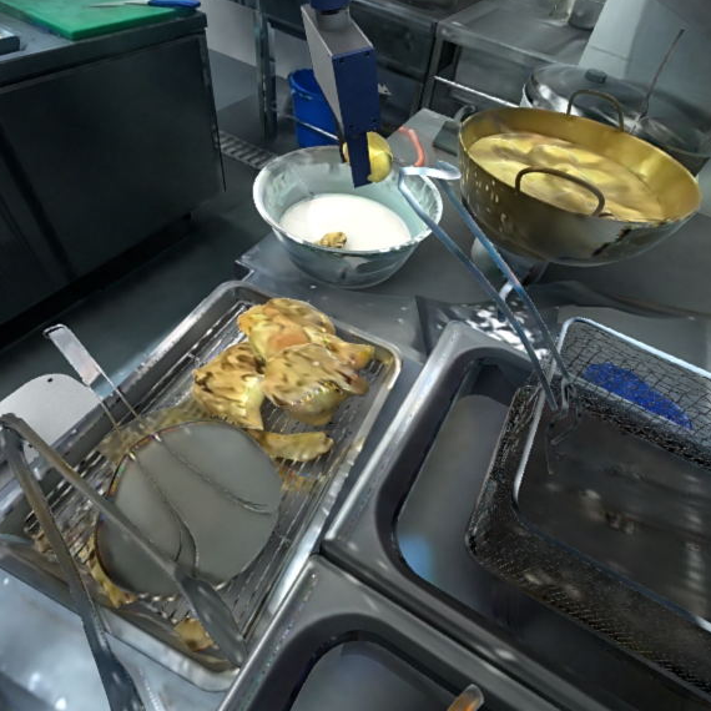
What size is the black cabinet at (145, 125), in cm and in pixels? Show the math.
Actual span ≈ 68.9 cm
Edges: (28, 186), (210, 92)
Span in pixels = √((210 - 28)² + (186 - 92)²) = 205 px
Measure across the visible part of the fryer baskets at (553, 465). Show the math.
Actual span ≈ 21.7 cm
Edges: (480, 566), (643, 343)
Span in pixels = √((643 - 480)² + (566 - 343)²) = 276 px
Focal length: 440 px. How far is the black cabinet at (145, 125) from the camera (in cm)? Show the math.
Distance from the camera = focal length × actual span / span in pixels = 440 × 68.9 / 205 = 147.9 cm
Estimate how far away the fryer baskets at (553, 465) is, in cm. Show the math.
Distance from the camera = focal length × actual span / span in pixels = 440 × 21.7 / 276 = 34.6 cm
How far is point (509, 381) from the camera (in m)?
0.46
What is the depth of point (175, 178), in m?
1.65
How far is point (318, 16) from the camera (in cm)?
46.0
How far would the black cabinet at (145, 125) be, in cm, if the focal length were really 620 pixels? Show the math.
Distance from the camera = focal length × actual span / span in pixels = 620 × 68.9 / 205 = 208.4 cm
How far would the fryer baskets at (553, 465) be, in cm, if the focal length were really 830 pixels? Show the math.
Distance from the camera = focal length × actual span / span in pixels = 830 × 21.7 / 276 = 65.3 cm
